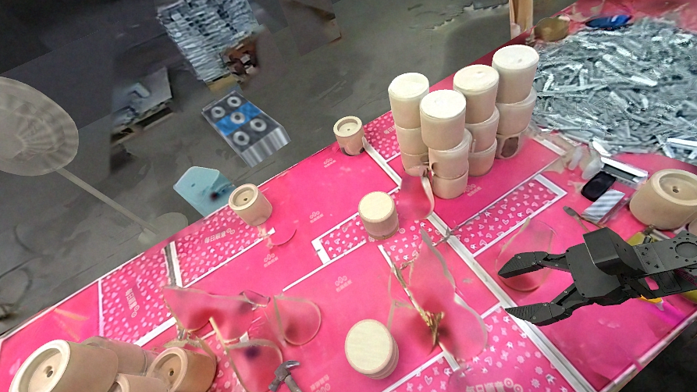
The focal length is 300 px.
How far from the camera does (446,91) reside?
2.766 ft

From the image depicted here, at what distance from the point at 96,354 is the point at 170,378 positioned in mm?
224

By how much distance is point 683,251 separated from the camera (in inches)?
13.92

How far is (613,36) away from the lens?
1317 millimetres

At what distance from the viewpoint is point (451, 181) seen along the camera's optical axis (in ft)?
3.29

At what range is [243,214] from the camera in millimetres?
1167

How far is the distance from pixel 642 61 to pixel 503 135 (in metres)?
0.71

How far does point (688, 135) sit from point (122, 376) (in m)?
1.82

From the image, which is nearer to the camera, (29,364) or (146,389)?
(29,364)

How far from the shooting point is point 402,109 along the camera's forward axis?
36.14 inches

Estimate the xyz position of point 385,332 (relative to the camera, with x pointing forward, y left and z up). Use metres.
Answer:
(0.771, -0.096, -0.344)

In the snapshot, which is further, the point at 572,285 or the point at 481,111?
the point at 481,111

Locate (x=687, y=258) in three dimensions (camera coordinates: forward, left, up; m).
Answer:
(0.346, -0.404, -0.073)

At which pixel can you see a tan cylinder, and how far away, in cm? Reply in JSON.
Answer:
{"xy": [197, 375], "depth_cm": 88.7}

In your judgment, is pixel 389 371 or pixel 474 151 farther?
pixel 474 151

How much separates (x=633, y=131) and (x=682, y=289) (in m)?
0.91

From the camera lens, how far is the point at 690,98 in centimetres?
100.3

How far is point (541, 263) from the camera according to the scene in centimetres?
51.2
